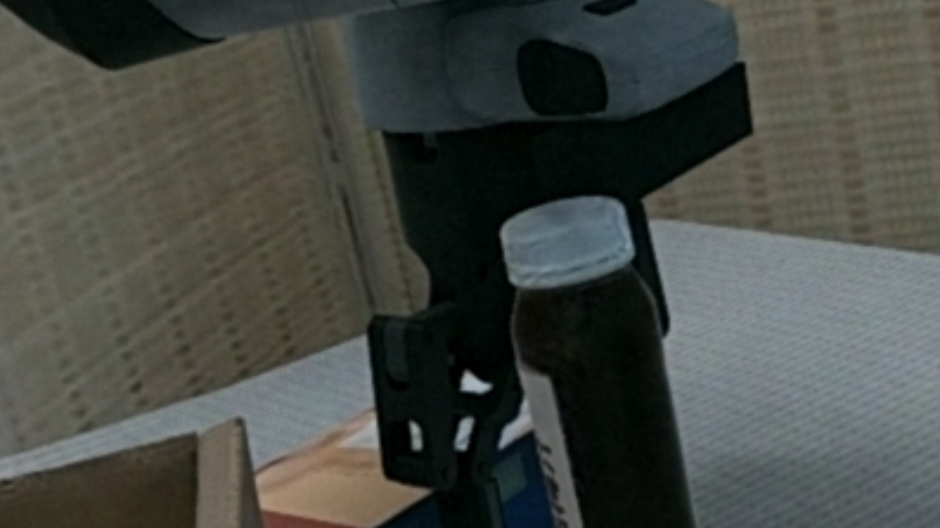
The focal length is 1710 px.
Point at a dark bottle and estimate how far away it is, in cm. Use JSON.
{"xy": [571, 346], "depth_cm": 48.0}
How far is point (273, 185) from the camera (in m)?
1.254
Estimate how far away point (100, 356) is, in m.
1.100
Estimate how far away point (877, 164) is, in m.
1.195
